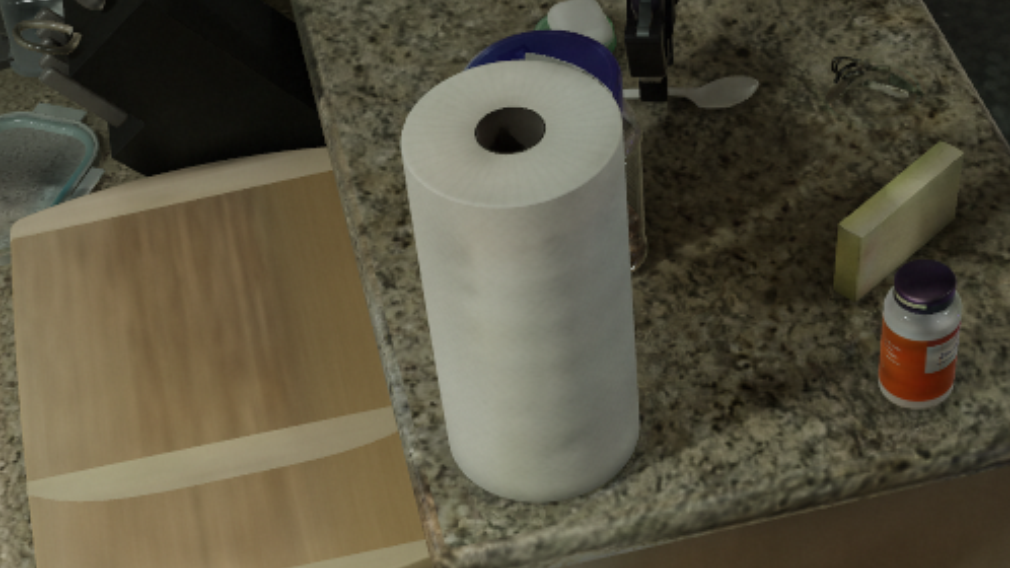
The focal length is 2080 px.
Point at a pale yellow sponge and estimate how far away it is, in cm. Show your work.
Location: (927, 211)
Edge pixels: (833, 274), (961, 167)
Span in the image = √((961 - 833)² + (274 - 167)²) = 167 px
Physical span ≈ 12.1 cm
Distance from the camera = focal length × physical span / span in the image = 2080 × 12.1 / 167 = 150.7 cm
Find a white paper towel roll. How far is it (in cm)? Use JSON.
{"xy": [542, 199], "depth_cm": 122.7}
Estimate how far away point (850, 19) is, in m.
1.707
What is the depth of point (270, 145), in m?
1.858
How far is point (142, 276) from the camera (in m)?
1.782
